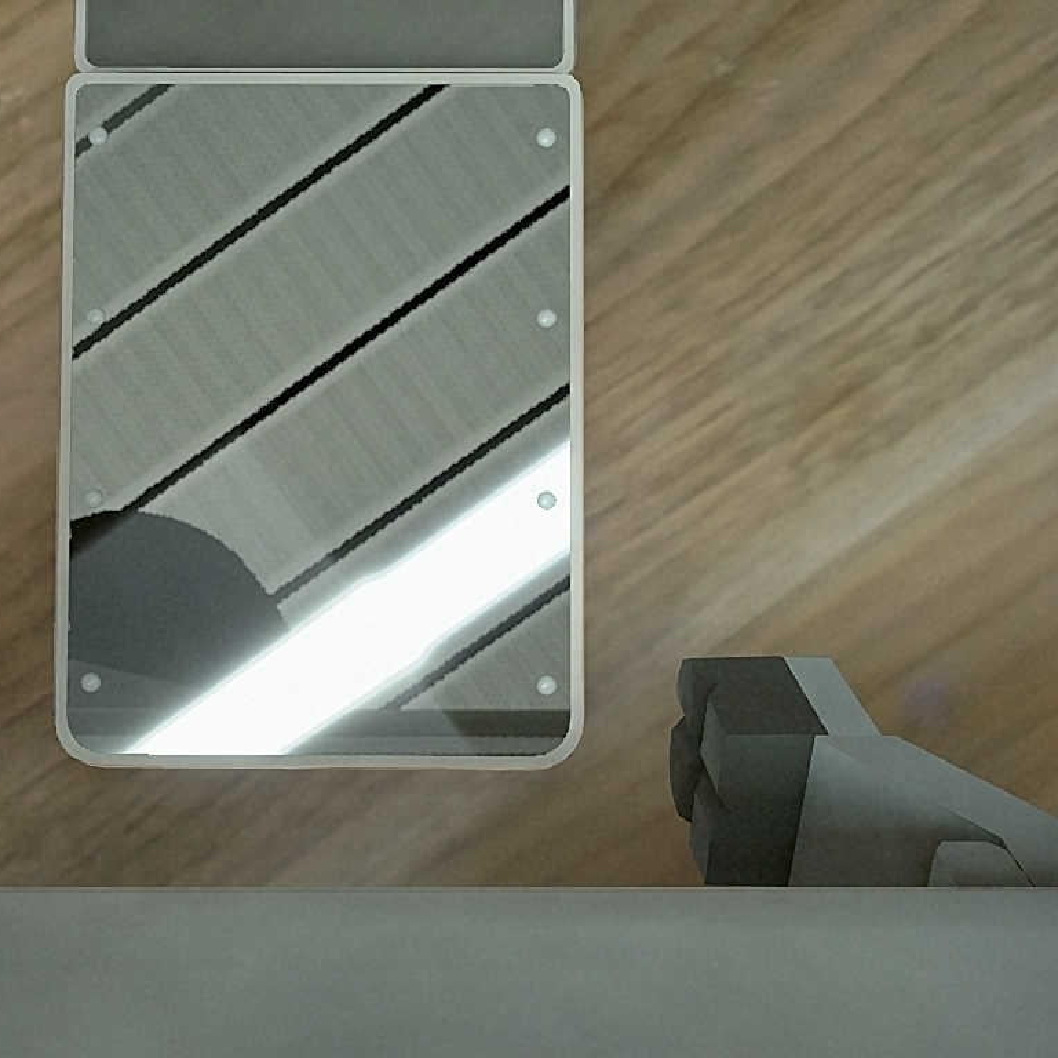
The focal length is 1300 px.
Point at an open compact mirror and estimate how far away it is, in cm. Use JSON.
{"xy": [407, 309], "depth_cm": 15.5}
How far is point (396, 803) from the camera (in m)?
0.21
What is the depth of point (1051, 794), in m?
0.21
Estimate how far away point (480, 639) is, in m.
0.15
